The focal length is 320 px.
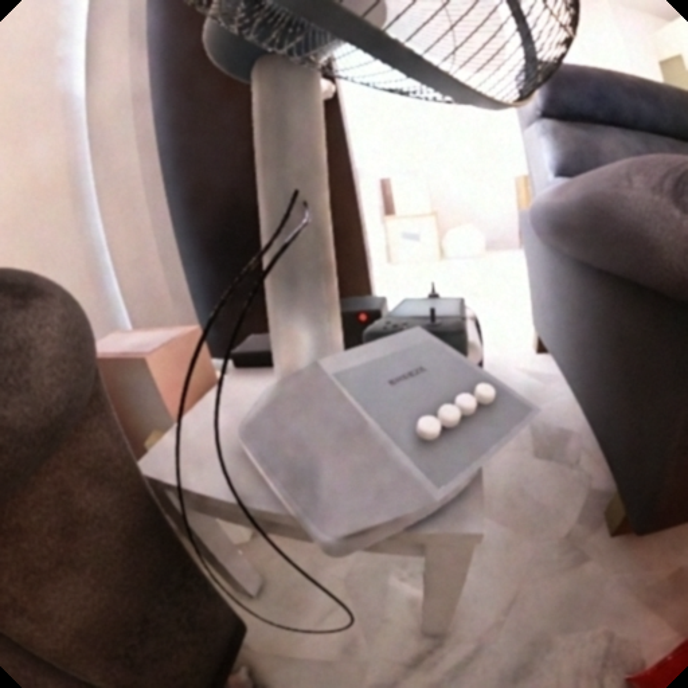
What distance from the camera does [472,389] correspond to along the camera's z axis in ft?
0.758

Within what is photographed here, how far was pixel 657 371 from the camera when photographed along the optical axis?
0.860ft

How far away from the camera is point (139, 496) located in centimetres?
21.4

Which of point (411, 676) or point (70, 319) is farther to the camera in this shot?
point (411, 676)

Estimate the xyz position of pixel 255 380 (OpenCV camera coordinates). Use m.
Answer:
(-0.129, 0.054, 0.463)

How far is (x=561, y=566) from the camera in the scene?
0.359 metres

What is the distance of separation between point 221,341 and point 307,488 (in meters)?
1.232

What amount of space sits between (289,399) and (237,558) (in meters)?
0.326

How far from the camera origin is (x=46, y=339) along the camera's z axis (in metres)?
0.127

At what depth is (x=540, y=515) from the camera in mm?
464

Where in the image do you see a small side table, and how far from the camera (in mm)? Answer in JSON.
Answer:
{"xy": [465, 527], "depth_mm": 197}

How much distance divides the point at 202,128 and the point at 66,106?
709 mm

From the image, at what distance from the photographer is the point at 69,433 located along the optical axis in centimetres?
15.9

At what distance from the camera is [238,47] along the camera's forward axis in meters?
0.177

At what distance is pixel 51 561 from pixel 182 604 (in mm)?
154

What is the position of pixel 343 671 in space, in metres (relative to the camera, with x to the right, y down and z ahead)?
(-0.001, 0.460, 0.290)

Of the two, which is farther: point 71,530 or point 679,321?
point 679,321

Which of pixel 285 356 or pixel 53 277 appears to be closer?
pixel 285 356
